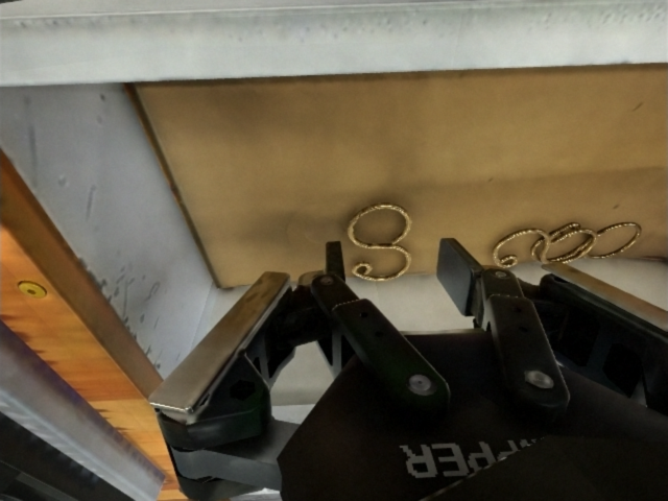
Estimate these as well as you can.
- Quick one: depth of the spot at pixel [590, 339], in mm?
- 111 mm.
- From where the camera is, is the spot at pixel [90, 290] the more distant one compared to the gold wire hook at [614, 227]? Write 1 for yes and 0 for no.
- 0
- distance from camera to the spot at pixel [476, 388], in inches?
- 3.1 in.
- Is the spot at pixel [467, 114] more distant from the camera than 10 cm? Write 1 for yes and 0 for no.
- 1
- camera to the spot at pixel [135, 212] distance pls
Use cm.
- 13.6 cm.
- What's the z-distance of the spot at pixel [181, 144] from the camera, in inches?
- 6.0 in.
